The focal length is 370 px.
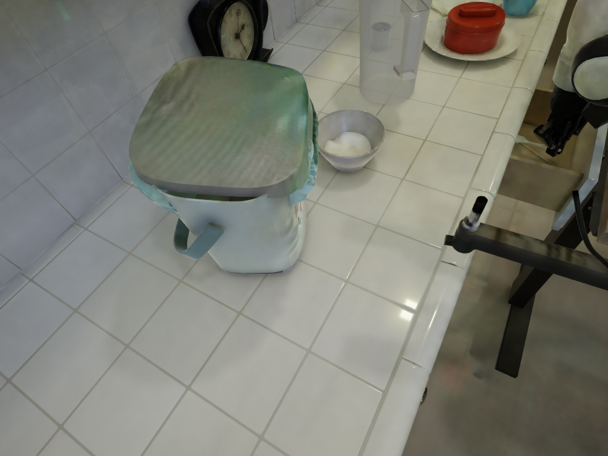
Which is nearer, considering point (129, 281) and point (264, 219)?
point (264, 219)

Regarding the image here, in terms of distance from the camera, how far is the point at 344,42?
93.5 cm

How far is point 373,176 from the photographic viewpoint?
648mm

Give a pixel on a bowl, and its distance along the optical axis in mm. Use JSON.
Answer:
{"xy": [352, 139], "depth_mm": 677}

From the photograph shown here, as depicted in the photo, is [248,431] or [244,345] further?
[244,345]

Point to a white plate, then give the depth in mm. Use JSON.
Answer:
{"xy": [435, 40], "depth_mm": 868}

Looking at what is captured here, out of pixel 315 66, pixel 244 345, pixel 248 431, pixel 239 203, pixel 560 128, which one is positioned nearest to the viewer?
pixel 239 203

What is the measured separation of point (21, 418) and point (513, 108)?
929 mm

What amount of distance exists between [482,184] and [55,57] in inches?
26.82

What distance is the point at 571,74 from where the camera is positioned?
0.56 metres

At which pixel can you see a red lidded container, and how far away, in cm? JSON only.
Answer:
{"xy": [469, 18], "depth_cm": 80.9}

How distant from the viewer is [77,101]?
578 mm

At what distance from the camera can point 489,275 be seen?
152.6cm

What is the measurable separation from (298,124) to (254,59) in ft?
1.75

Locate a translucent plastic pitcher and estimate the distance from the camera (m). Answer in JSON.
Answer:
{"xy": [400, 35], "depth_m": 0.648}

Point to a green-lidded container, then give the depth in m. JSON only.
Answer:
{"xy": [215, 139], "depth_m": 0.383}

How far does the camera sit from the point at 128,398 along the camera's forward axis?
460 mm

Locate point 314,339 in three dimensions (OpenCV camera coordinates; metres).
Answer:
(0.014, 0.146, 0.484)

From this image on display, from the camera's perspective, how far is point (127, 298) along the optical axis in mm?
546

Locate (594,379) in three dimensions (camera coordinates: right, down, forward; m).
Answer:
(0.990, 0.515, 1.261)

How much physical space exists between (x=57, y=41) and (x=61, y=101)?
8.4cm

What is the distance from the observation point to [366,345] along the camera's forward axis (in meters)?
0.47
